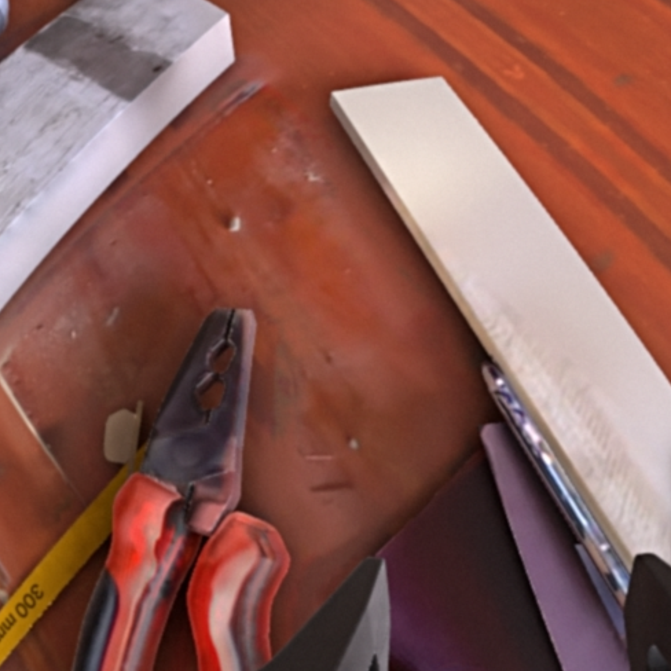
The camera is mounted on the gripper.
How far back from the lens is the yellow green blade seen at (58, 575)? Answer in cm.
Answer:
Roughly 20.1 centimeters from the viewpoint.
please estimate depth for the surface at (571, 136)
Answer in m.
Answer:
Approximately 0.283 meters.
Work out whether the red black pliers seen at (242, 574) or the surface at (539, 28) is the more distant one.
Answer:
It's the surface at (539, 28).
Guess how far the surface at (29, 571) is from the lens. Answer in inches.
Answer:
Depth: 8.0 inches.
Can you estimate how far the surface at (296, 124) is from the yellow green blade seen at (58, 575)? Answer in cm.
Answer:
About 21.8 centimeters apart.
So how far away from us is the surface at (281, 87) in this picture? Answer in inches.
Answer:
Maybe 11.8 inches.
